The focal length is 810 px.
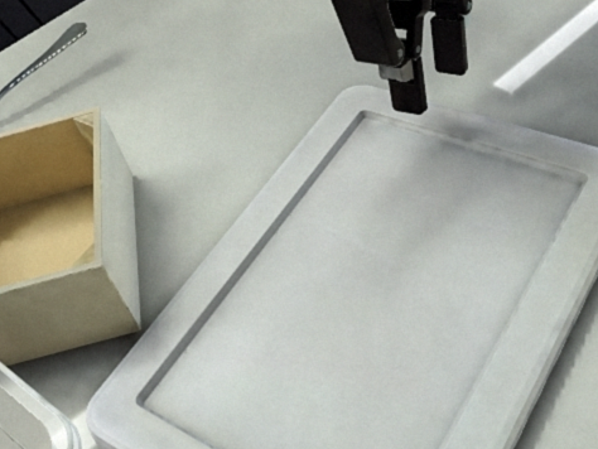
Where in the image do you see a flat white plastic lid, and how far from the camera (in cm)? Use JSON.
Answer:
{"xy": [473, 278], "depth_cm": 43.7}

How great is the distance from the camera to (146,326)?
0.467 meters

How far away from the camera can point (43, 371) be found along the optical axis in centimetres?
46.0

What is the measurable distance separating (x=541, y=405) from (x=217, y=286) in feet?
0.599

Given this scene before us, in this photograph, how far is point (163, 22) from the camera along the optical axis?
2.173 feet

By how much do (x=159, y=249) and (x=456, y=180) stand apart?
0.186m

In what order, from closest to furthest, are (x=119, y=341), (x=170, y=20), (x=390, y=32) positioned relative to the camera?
1. (x=390, y=32)
2. (x=119, y=341)
3. (x=170, y=20)

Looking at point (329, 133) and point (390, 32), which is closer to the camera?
point (390, 32)

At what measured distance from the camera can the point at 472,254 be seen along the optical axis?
0.447m

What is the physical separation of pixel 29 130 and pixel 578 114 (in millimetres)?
346

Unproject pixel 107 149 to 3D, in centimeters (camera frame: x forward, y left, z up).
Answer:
(49.5, 11.8, 4.6)

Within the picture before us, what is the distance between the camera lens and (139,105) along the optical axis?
0.598 meters

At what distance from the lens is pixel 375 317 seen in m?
0.432

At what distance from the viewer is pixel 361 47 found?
1.438 feet

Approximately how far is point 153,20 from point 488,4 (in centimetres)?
27.2

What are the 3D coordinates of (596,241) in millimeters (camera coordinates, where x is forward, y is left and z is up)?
(431, -158, -9)

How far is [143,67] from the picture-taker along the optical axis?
62.7cm

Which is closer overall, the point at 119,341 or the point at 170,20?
the point at 119,341
